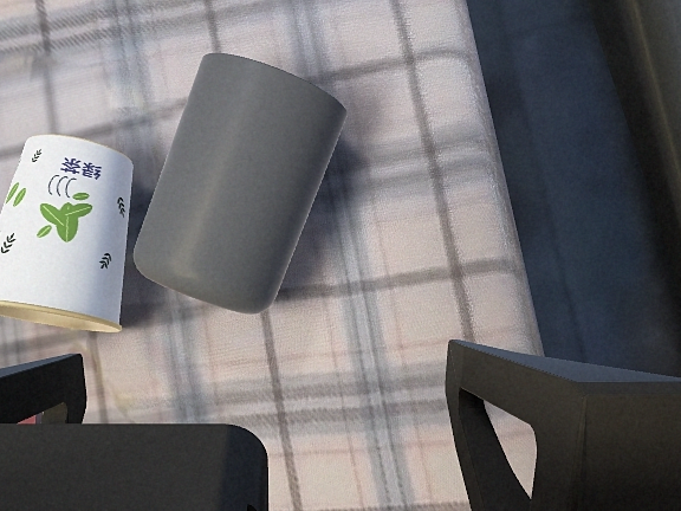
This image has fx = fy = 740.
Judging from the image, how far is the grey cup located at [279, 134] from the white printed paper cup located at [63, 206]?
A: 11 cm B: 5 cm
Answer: A
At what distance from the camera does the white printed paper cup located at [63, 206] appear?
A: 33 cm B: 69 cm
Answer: A
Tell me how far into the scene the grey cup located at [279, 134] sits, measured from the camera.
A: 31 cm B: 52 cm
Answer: A
